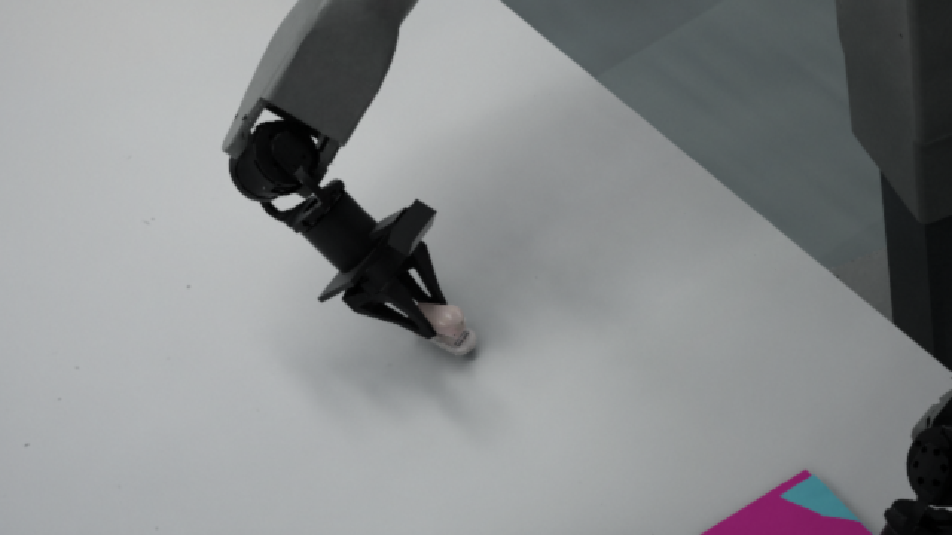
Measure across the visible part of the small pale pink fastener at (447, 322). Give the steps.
Real size ≈ 4.8 cm
Endpoints: (442, 304), (456, 354)
Size in the image = √((456 − 442)² + (354 − 304)²) = 52 px
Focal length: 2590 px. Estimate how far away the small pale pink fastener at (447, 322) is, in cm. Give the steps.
Depth = focal length × real size / size in the image = 2590 × 4.8 / 52 = 239.1 cm
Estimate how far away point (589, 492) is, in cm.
227.1
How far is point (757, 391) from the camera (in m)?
2.316
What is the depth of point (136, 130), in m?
2.706
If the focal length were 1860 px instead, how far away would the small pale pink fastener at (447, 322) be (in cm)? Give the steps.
Depth = focal length × real size / size in the image = 1860 × 4.8 / 52 = 171.7 cm
